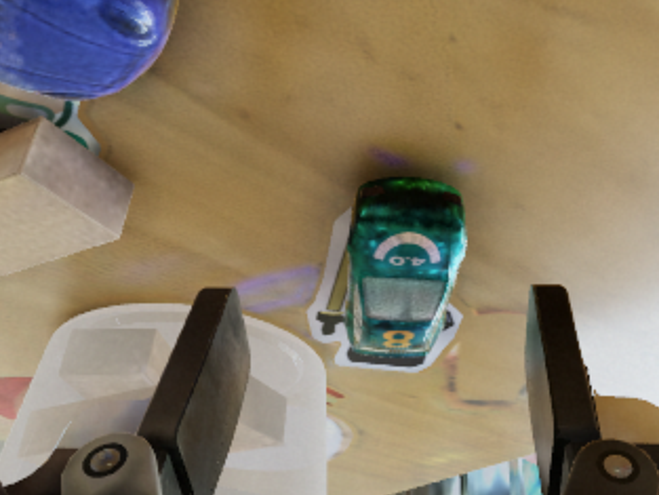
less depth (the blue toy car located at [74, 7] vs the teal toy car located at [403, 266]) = The blue toy car
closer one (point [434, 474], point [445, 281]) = Point [445, 281]
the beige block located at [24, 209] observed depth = 15 cm
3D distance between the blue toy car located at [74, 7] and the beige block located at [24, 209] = 6 cm
